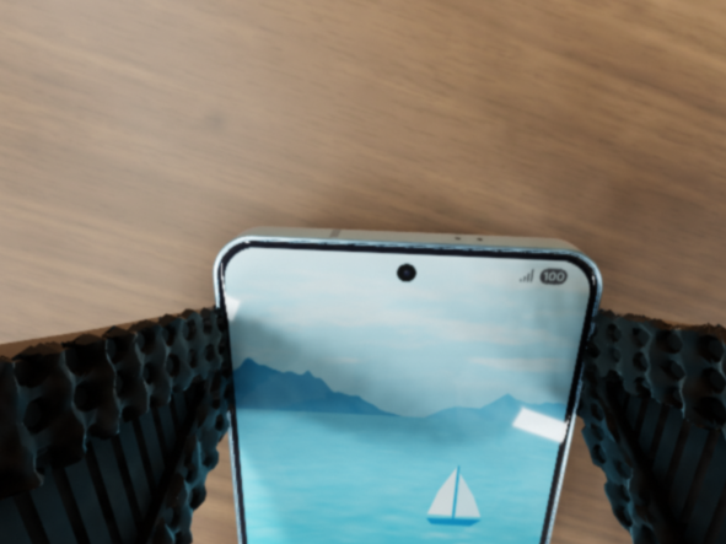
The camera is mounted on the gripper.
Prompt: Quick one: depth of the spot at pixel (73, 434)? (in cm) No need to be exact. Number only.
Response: 5

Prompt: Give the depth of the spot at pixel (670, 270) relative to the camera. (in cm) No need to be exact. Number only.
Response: 10

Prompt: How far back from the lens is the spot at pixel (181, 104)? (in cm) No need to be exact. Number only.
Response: 10

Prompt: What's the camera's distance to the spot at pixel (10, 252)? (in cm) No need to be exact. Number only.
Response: 11

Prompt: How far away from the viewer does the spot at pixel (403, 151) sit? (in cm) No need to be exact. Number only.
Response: 10

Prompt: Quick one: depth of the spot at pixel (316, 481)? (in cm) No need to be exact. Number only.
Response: 10

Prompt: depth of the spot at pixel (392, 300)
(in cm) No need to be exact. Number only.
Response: 8

